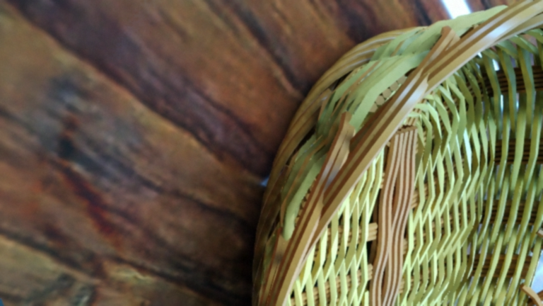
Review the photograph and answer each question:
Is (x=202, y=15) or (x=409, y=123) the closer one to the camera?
(x=202, y=15)

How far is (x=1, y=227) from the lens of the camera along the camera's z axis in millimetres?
124

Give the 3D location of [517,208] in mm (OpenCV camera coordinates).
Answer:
(93, 21, 207)

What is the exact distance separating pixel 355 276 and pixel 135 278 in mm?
77

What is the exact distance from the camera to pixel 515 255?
218 millimetres

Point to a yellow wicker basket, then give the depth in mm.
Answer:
(394,74), 119 mm

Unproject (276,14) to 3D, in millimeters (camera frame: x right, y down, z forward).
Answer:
(1, -36, 141)

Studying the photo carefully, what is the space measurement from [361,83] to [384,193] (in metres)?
0.06

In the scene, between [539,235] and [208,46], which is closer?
[208,46]

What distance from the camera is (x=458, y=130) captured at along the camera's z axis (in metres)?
0.19

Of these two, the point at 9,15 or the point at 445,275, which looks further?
the point at 445,275

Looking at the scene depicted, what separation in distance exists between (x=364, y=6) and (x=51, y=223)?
102mm

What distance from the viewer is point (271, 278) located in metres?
0.13

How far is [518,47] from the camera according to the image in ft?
0.53

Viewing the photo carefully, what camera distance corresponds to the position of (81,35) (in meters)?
0.12

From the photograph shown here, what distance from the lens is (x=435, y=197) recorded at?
7.71 inches

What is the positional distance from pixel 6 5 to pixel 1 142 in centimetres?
2.9

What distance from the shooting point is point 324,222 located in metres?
0.11
